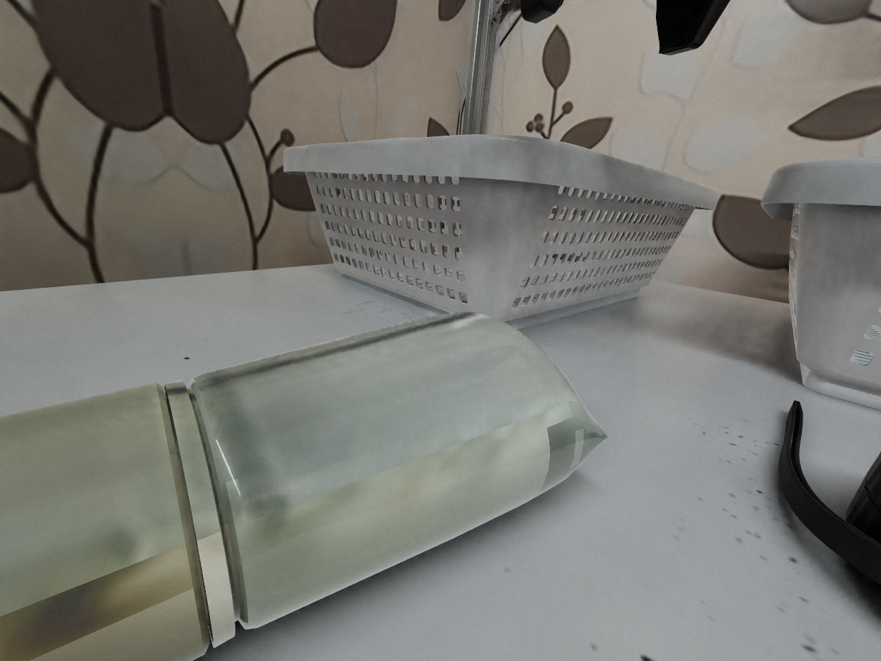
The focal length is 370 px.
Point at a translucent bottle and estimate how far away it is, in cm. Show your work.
Location: (453, 396)
Endpoints: (320, 343), (416, 554)
Size in pixels = √((416 - 320)² + (554 - 343)²) = 232 px
Physical size ≈ 4.3 cm
Distance from the camera = focal length × physical size / size in pixels = 370 × 4.3 / 232 = 6.9 cm
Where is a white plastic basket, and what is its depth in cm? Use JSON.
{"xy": [515, 290], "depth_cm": 21.6}
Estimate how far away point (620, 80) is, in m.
0.529
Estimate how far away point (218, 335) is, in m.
0.197
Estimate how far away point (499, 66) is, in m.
0.630
